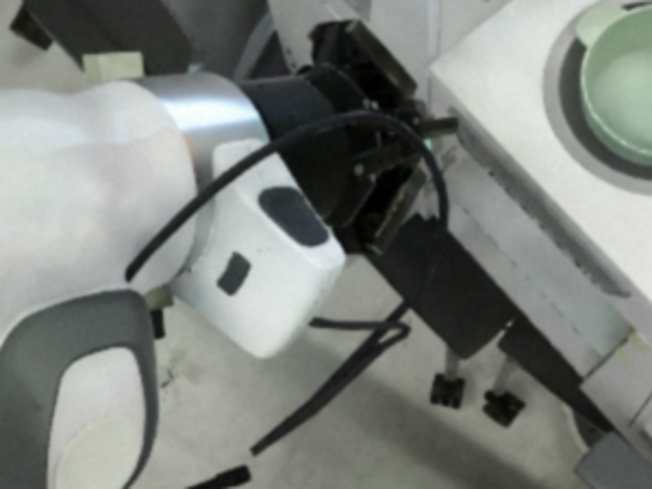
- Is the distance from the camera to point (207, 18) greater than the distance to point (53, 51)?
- no
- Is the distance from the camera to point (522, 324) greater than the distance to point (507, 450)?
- no
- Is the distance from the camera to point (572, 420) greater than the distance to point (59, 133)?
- yes
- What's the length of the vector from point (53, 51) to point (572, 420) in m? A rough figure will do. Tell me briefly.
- ~1.1 m
